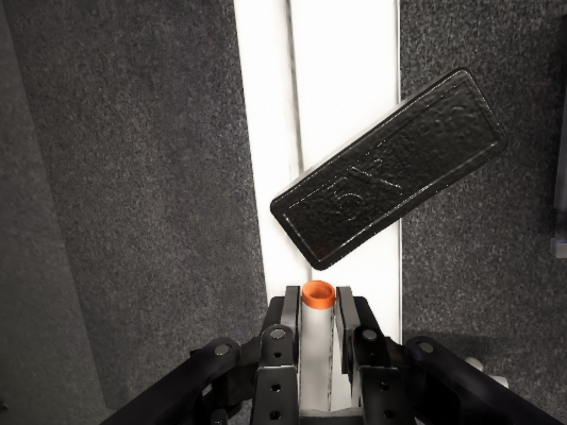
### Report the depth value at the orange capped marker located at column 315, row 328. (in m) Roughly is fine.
0.15 m

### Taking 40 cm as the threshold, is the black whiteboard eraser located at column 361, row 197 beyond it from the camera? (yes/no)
no

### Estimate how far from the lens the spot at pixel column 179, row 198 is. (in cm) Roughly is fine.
122 cm

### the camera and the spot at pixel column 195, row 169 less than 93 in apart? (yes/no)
yes

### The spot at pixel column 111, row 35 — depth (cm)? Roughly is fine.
115 cm

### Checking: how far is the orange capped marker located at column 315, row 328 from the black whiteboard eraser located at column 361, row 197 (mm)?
72 mm

